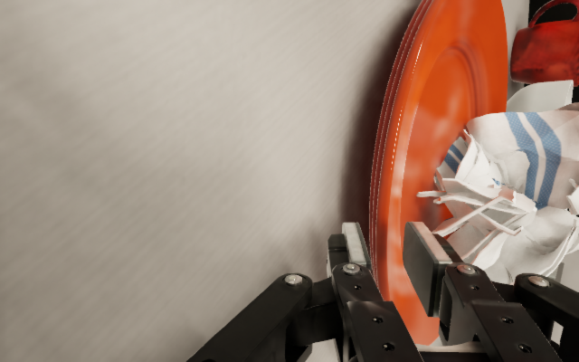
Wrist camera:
Operator: How far apart, point to point, are the spot at [465, 339] and the spot at [81, 168]? Answer in centimetres.
Robot: 11.1 cm
Operator: Tell me how far into the scene the spot at [465, 339] sits, measured from the camera. Answer in centimetres.
Robot: It's roughly 10.1 cm from the lens.
Operator: Would the spot at [113, 163] be more than 23 cm from the camera in this shot?
Robot: No
